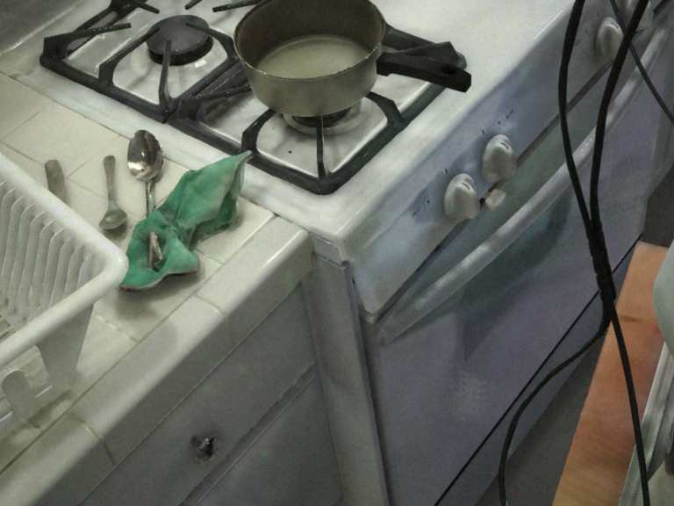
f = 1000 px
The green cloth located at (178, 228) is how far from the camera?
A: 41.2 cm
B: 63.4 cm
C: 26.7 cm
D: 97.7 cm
D
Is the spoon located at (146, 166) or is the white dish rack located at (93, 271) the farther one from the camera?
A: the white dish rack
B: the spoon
B
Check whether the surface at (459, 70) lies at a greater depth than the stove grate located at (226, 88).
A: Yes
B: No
B
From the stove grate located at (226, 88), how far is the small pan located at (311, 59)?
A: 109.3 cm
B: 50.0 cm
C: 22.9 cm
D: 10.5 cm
D
